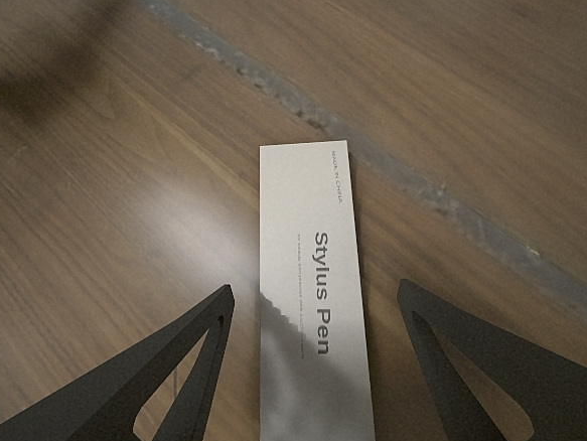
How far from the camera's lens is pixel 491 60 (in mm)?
155

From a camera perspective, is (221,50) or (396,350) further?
(221,50)

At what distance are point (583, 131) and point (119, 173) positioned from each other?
0.335m

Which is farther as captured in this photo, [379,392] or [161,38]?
[161,38]

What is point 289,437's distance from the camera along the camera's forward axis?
0.335 feet

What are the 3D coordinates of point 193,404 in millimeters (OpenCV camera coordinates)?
(-38, 70, 78)

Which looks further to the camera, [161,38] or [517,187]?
[161,38]

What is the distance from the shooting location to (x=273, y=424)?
104mm

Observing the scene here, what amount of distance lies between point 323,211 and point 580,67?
223mm

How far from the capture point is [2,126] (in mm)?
178

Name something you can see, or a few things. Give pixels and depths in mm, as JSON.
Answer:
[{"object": "white flat box", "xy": [301, 238], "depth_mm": 123}]

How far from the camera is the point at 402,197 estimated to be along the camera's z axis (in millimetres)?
138

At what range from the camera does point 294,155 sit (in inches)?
5.30

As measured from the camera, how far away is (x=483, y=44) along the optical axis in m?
0.158

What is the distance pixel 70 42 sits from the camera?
0.192m

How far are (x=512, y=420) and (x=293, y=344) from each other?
0.127m

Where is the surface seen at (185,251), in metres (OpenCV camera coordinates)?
(-0.074, 0.022, 0.142)

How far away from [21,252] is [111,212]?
0.069 m
